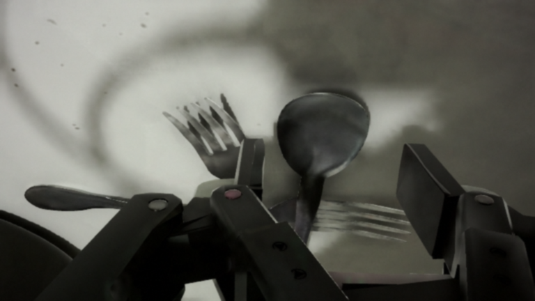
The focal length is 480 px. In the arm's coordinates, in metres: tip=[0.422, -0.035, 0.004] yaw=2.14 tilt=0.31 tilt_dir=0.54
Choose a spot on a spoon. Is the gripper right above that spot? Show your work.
Spoon: pixel (303, 132)
Going straight down, the gripper lands at: (321, 104)
Gap right in the image ≈ -0.005 m
Gap up in the image ≈ -0.019 m
Image right, in the arm's axes = (cos(yaw), sin(yaw)) = (cos(2.14), sin(2.14)) = (-0.539, 0.842)
Image up, in the arm's axes = (-sin(yaw), cos(yaw)) = (-0.842, -0.539)
Move = gap right · image right + gap up · image up = -0.005 · (-0.539, 0.842) + (-0.019) · (-0.842, -0.539) = (0.019, 0.006) m
Goal = tip + move = (0.422, -0.035) + (0.019, 0.006) = (0.441, -0.029) m
Distance to move = √(0.019² + 0.006²) = 0.01992 m
Lined up (within 0.02 m)? 0.01992 < 0.02, so yes
